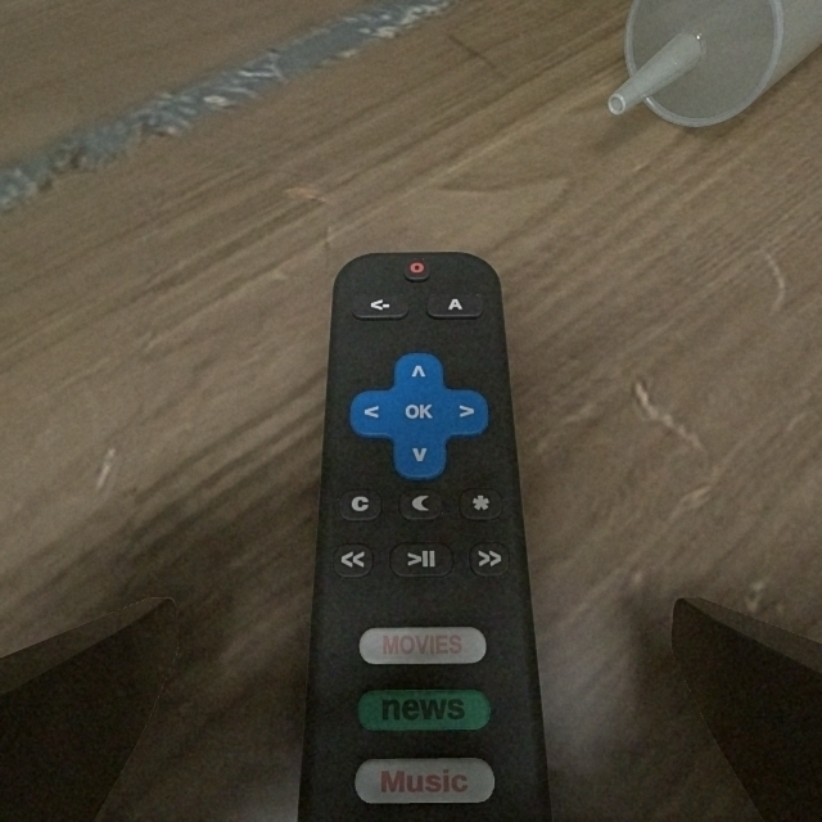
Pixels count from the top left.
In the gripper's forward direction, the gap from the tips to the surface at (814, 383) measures 5 cm.
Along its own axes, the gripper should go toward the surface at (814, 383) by 10 cm to the right and 4 cm up.
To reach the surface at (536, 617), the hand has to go right.
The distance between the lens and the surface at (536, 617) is 11 cm.
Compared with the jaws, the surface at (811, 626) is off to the right.
